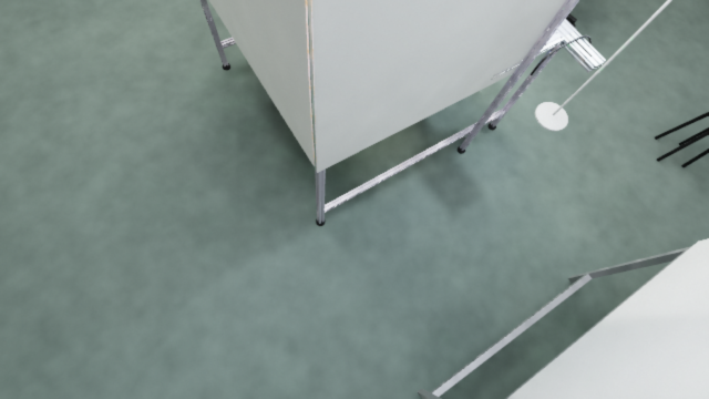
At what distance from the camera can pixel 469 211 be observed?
2.117m

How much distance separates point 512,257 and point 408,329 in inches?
28.53

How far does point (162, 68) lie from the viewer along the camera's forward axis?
7.503ft

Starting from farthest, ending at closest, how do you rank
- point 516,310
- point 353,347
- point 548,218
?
point 548,218
point 516,310
point 353,347

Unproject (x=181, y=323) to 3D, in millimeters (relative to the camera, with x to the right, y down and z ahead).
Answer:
(-849, 605, 1774)

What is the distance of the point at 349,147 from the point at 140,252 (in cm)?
130.8

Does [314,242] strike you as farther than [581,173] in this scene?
No

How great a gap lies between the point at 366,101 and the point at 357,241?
104.3 centimetres

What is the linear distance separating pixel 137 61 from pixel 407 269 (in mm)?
2100

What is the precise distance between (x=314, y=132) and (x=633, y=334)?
1.072m

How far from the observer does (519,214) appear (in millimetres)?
2137

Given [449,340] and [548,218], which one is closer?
[449,340]

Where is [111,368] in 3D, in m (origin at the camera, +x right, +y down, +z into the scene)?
(-1.128, 0.784, 1.680)

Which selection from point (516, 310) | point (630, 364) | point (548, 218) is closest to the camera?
point (630, 364)

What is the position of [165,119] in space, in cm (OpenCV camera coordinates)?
(-112.7, -47.9, 216.2)

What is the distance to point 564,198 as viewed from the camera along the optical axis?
219.9 cm

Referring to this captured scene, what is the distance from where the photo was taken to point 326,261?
1942 mm

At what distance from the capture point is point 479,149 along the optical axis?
2.274 meters

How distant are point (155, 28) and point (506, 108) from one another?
2.303 meters

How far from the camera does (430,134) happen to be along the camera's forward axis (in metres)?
2.281

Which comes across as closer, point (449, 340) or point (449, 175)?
point (449, 340)

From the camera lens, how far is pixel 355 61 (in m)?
0.894

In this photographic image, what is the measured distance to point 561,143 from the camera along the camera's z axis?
7.682 ft
